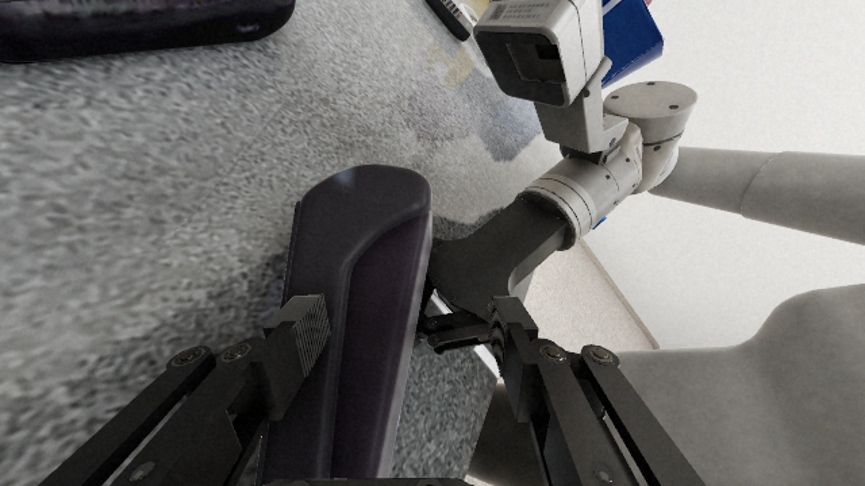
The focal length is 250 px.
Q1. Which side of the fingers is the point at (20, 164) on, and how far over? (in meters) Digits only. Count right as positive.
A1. -0.160

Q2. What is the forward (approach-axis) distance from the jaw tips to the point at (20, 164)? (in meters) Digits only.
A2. 0.034

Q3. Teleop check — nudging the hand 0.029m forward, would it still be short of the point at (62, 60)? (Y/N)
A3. Y.

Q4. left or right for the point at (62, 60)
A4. left

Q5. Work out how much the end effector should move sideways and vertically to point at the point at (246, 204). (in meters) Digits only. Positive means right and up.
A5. [-0.102, 0.023]

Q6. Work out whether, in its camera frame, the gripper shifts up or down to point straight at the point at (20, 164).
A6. up

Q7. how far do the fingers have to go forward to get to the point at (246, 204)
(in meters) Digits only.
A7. 0.075

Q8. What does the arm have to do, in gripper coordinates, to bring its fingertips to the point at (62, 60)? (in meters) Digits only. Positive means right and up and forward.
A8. [-0.170, 0.094, 0.070]

